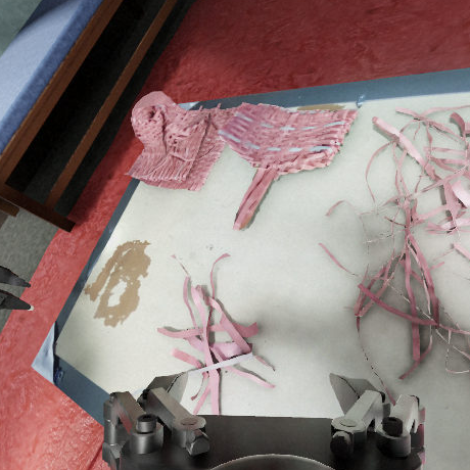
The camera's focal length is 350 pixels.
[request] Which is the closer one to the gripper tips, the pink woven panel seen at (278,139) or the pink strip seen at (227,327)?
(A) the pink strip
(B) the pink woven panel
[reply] A
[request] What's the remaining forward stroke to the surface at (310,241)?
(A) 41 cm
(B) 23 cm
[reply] B
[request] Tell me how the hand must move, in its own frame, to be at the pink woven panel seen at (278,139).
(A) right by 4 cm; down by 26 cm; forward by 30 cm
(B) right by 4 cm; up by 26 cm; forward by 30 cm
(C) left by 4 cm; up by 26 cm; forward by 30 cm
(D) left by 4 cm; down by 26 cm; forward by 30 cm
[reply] B
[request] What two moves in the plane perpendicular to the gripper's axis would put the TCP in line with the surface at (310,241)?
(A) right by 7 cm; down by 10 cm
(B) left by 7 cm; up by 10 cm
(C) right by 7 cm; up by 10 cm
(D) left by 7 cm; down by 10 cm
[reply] C
